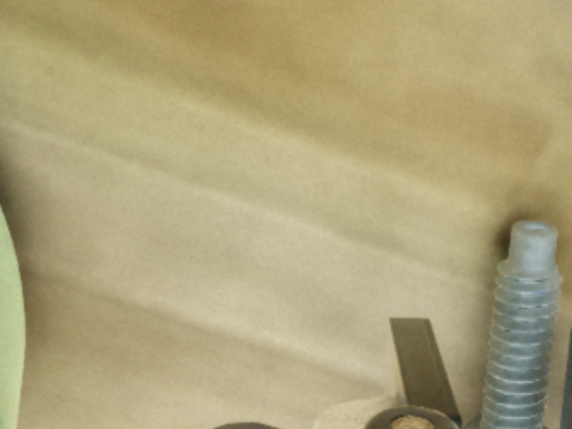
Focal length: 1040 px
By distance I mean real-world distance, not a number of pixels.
What's the spatial distance between the point at x=118, y=306 and the point at x=87, y=383? Tell me briefly.
Answer: It comes to 19 mm.
How far is the point at x=564, y=35 from where the picture was taken? Tell me briefly.
Answer: It's 164 mm away.
Find the depth of the point at x=513, y=277. Tell me briefly.
Answer: It's 172 mm away.
How far is the point at x=87, y=383 from where the picture was taken? Tell me briefly.
Answer: It's 196 mm away.
Judging from the image, how far is the point at x=564, y=35 from the point at x=340, y=400? Tell me briefly.
Answer: approx 78 mm
What's the range from the camera to the point at x=118, y=306? Tell me briefly.
Answer: Somewhere near 188 mm.
